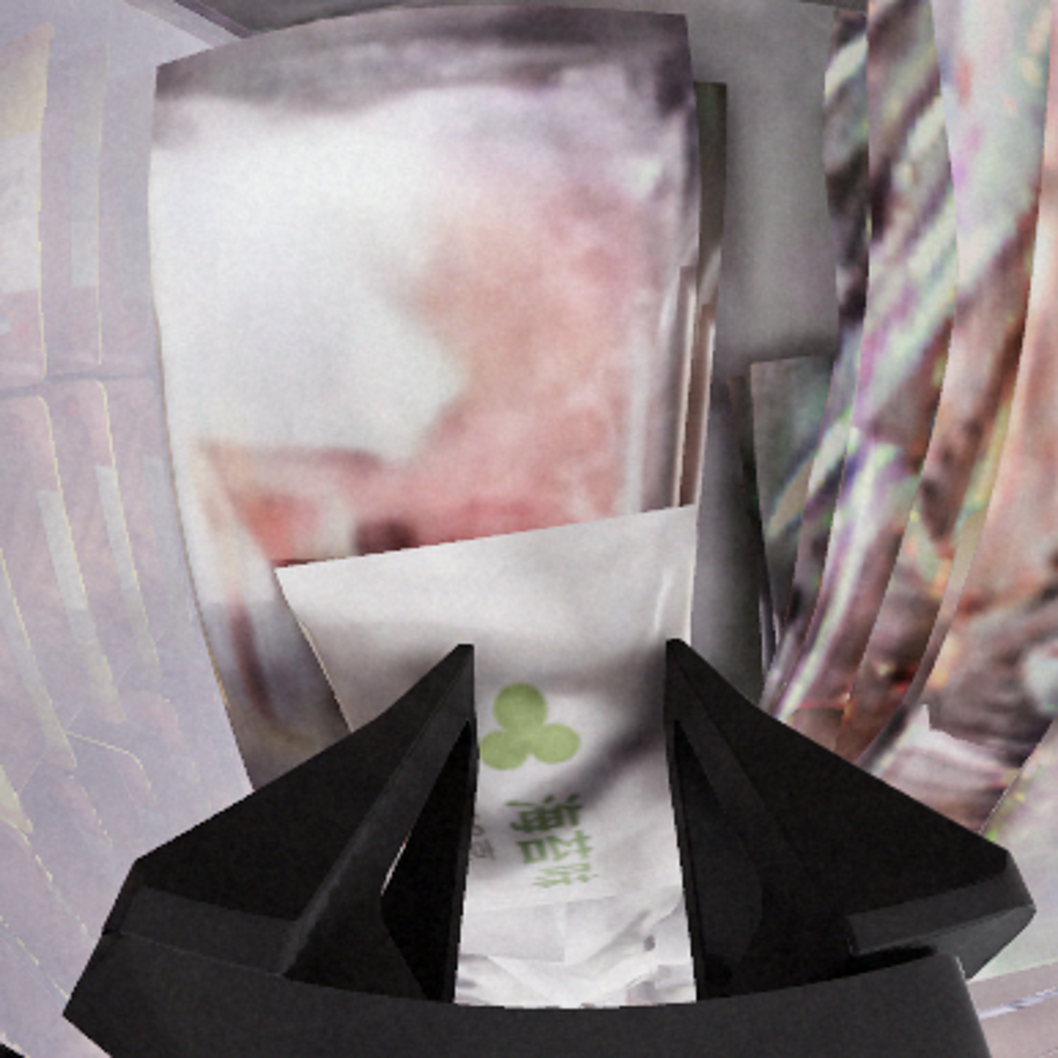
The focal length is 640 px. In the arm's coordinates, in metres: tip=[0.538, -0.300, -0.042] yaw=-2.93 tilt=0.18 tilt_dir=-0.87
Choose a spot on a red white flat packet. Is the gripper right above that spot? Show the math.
Red white flat packet: at (497, 264)
Going straight down, the gripper lands at: (574, 649)
Offset right in the image ≈ -0.011 m
Offset up in the image ≈ 0.071 m
Image right, in the arm's axes = (cos(yaw), sin(yaw)) = (cos(-2.93), sin(-2.93)) = (-0.978, -0.210)
Image up, in the arm's axes = (-sin(yaw), cos(yaw)) = (0.210, -0.978)
Move = offset right × image right + offset up × image up = -0.011 × (-0.978, -0.210) + 0.071 × (0.210, -0.978) = (0.026, -0.067) m
Goal = tip + move = (0.538, -0.300) + (0.026, -0.067) = (0.564, -0.367) m
Distance to move = √(0.026² + (-0.067)²) = 0.072 m
Lined up (within 0.02 m)? 0.072 ≥ 0.02, so no
